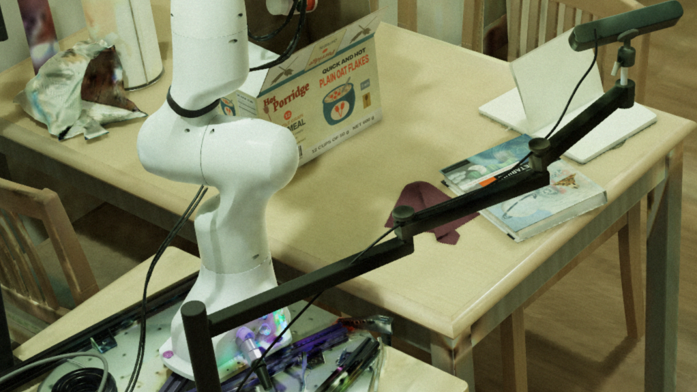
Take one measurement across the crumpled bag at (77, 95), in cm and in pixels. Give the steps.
Physical size ≈ 19.9 cm
Endpoints: (33, 117), (121, 74)
Size in pixels = sqrt((121 - 33)^2 + (117 - 74)^2) = 98 px
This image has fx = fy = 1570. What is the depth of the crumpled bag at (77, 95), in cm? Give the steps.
Depth = focal length * physical size / size in pixels = 1570 * 19.9 / 98 = 318.8 cm
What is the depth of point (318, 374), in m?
2.502
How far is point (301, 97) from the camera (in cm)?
290.2
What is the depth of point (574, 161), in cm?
290.8
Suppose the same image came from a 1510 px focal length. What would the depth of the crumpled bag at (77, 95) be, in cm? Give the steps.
Depth = focal length * physical size / size in pixels = 1510 * 19.9 / 98 = 306.6 cm
